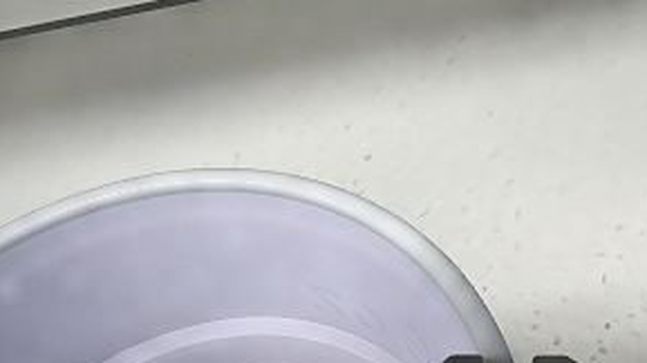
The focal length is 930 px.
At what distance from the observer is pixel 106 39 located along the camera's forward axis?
458 mm

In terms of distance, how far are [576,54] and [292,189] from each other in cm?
28.2

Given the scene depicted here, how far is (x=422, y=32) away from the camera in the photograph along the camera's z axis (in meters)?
0.416

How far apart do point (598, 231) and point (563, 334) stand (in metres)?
0.045

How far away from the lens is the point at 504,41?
0.401 m

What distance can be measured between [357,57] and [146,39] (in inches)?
4.11

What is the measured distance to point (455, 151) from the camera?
1.199 feet

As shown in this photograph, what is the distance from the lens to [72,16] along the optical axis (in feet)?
1.525

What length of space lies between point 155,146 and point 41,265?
0.264m

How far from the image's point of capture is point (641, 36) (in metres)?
0.385

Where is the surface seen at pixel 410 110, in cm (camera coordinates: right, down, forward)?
(3.6, -2.9, 38.5)

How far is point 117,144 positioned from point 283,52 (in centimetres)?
8.2

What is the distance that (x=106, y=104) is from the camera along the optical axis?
1.402 feet

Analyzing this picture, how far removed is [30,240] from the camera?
0.456 feet

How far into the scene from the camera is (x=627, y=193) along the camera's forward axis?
33.3 centimetres

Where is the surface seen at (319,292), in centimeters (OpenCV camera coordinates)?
(0.0, 1.7, 14.7)

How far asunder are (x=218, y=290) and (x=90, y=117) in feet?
0.939

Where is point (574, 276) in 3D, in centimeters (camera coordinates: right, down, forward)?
(8.7, 3.3, 31.6)
